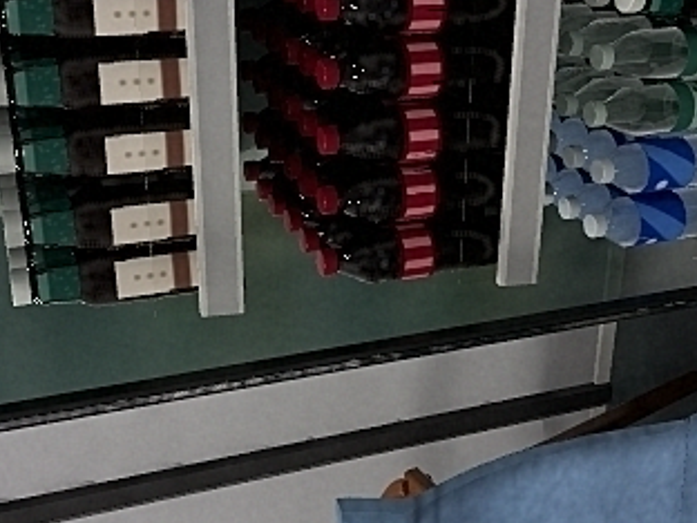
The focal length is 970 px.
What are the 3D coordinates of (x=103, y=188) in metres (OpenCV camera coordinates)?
(-0.258, -0.077, 1.038)

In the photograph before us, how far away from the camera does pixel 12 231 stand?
99.3 centimetres

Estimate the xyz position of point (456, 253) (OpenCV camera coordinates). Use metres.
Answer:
(0.127, -0.009, 1.131)

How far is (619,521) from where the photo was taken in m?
0.208

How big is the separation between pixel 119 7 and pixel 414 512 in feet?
2.771

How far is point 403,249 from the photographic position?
1.106 meters

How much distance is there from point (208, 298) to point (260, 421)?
90.4 centimetres

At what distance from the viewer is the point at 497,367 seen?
208.2 cm

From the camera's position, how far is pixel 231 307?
1073mm

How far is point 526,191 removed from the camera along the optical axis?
1105 millimetres

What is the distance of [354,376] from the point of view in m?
1.962

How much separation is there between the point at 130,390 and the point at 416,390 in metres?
1.130

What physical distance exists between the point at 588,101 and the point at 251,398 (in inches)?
38.98

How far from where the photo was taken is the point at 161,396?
0.972 meters

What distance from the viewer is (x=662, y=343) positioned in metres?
1.988

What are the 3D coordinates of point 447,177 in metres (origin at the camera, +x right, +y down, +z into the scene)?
(0.113, -0.095, 1.097)
